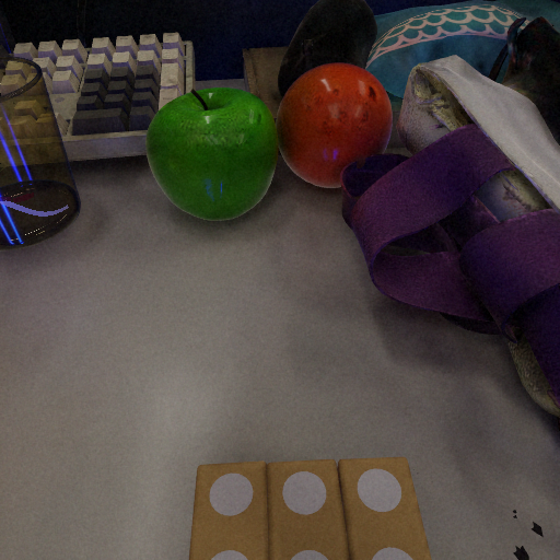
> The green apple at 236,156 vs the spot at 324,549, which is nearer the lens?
spot at 324,549
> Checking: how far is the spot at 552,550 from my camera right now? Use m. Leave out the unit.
0.168
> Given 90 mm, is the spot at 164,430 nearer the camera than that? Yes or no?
No
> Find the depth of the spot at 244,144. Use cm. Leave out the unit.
27.4
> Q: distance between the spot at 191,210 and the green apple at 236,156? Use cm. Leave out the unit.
4.7
